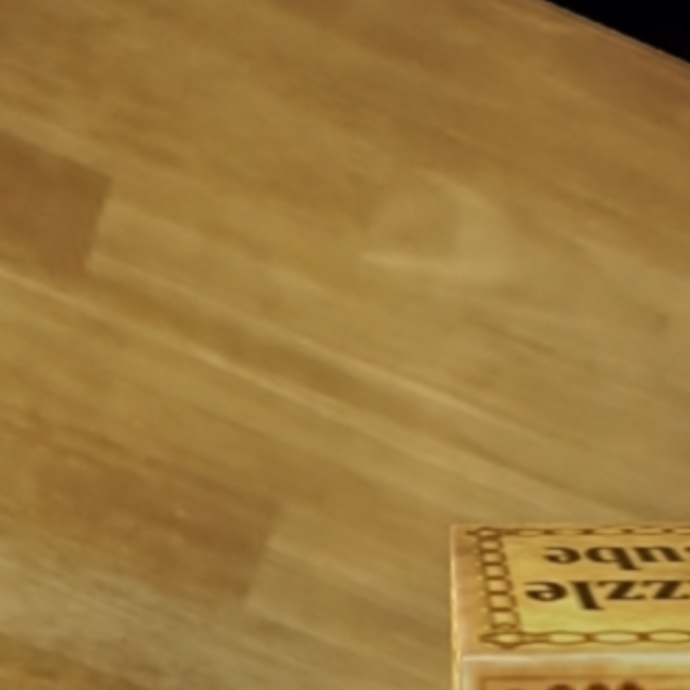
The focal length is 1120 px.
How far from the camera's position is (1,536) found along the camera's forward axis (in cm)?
26.2

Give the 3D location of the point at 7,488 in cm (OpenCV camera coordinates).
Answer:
(-7.7, 3.3, 26.1)

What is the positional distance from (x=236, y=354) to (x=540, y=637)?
0.447 feet

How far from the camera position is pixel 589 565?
0.159 m

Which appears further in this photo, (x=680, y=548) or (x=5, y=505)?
(x=5, y=505)

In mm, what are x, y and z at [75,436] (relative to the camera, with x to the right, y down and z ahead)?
(-61, 21, 258)

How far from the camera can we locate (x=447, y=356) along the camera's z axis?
0.820 feet

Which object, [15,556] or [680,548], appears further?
[15,556]

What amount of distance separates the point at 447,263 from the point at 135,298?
69 millimetres

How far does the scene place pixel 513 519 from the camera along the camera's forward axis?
252 mm

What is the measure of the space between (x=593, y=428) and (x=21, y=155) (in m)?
0.139

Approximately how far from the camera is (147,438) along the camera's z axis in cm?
25.7

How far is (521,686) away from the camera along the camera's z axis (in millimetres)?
125

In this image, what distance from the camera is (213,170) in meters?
0.250

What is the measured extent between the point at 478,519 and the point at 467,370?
3.4cm

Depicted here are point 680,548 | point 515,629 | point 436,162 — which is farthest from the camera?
point 436,162

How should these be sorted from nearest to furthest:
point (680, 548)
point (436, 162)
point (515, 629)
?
point (515, 629)
point (680, 548)
point (436, 162)

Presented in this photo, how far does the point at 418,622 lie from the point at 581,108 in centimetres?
12.1

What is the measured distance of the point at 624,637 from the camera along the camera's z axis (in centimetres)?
12.9

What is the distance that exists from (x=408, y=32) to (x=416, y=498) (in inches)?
3.98

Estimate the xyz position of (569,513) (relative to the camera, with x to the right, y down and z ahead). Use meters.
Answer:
(0.051, 0.039, 0.251)

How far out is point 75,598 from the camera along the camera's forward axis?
0.262 metres
